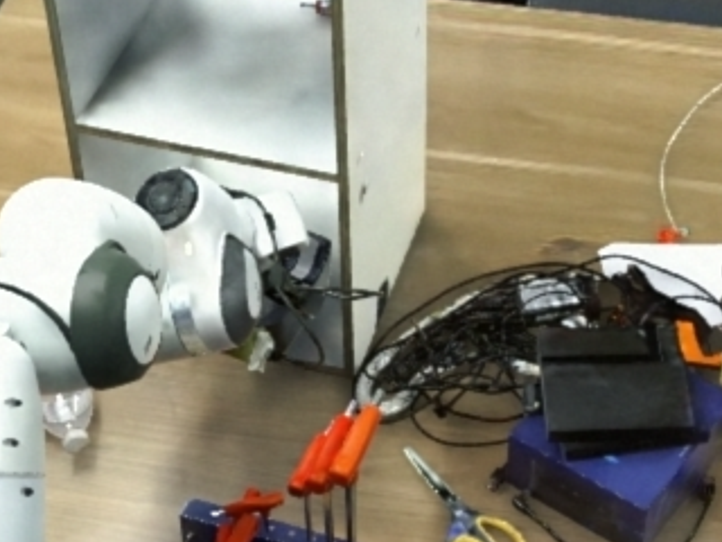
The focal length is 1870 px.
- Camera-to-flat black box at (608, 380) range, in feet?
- ~6.5 feet
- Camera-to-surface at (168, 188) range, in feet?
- ~6.0 feet
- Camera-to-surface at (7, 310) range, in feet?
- ~4.7 feet
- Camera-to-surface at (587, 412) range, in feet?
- ~6.4 feet
